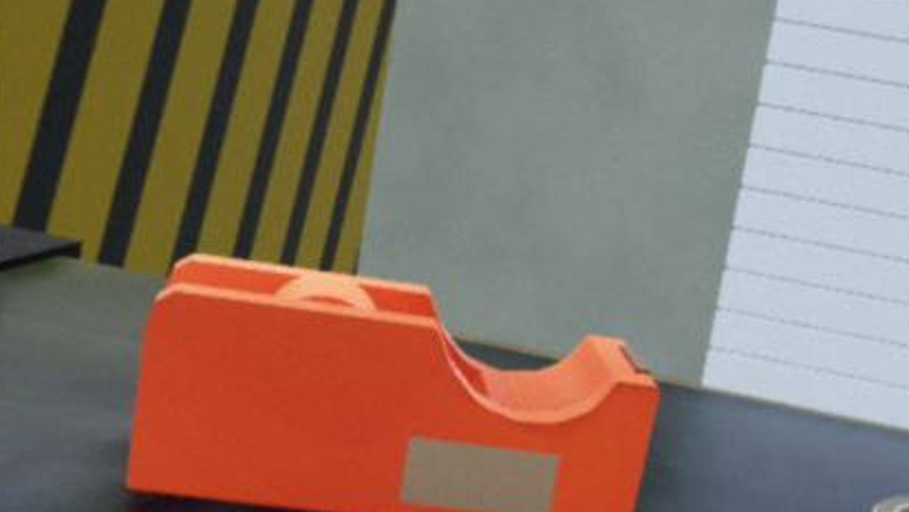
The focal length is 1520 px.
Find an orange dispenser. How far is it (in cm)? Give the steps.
Position in the image: (396, 455)
Endpoints: (139, 384), (648, 447)
Size in the image = √((648 - 139)² + (447 - 384)²) = 513 px
Real size ≈ 9.6 cm
Depth = focal length · real size / size in the image = 1520 · 9.6 / 513 = 28.4 cm
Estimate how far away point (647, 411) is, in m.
0.290
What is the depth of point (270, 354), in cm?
27.9
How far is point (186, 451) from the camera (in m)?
0.281
